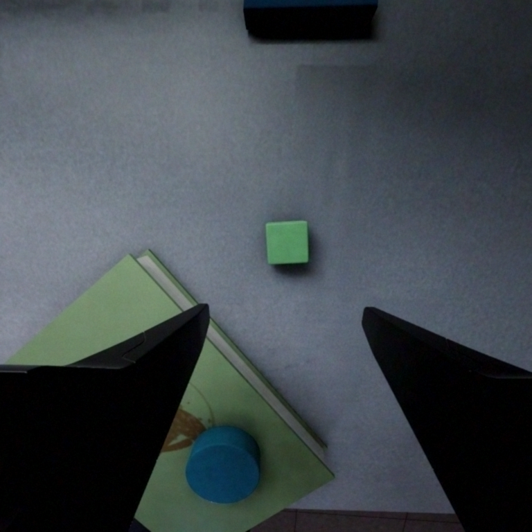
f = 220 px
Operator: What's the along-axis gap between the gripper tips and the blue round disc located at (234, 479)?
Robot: 0.006 meters
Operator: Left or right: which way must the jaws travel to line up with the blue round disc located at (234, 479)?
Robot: Left
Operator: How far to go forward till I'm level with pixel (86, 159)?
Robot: 0.073 meters
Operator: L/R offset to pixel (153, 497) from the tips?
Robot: Left: 0.102 meters
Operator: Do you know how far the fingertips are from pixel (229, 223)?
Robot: 0.085 meters
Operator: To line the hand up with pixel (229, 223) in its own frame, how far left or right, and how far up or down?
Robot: Left: 0.037 meters, up: 0.036 meters
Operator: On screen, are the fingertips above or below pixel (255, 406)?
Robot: Above
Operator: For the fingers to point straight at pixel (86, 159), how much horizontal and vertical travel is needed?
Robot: Left: 0.137 meters, up: 0.079 meters
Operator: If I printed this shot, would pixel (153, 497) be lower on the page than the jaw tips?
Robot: Yes
